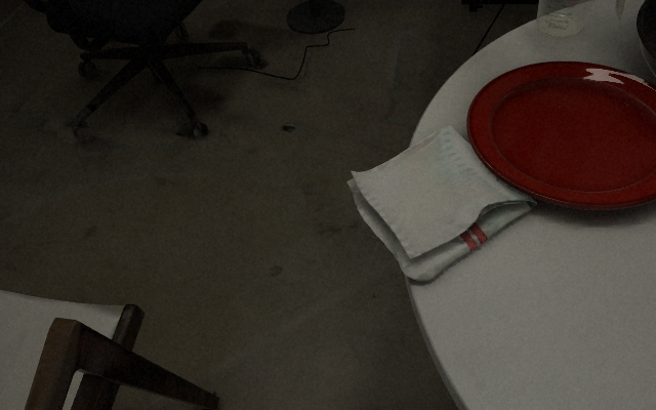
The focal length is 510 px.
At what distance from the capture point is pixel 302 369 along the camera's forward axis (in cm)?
125.0

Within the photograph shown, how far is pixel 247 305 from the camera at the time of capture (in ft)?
4.519

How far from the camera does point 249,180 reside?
5.472 feet

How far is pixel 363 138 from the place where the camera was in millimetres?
1735

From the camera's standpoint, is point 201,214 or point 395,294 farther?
point 201,214

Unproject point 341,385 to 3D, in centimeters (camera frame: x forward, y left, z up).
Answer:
(121.5, -3.3, -42.8)

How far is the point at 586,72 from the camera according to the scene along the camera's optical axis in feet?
2.262

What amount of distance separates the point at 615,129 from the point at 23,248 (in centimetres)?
162.8

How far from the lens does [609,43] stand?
75.5 cm

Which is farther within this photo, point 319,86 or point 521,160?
point 319,86

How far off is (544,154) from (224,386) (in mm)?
948

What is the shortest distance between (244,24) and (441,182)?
6.289 ft

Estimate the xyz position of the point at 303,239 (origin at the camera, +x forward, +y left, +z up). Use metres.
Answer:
(1.497, 0.070, -0.100)

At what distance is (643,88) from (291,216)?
105.2 centimetres

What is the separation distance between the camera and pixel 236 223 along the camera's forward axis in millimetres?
1560

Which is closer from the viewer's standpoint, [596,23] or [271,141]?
[596,23]

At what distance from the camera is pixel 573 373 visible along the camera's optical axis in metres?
0.463

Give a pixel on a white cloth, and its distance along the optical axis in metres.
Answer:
[416, 221], 0.560 metres
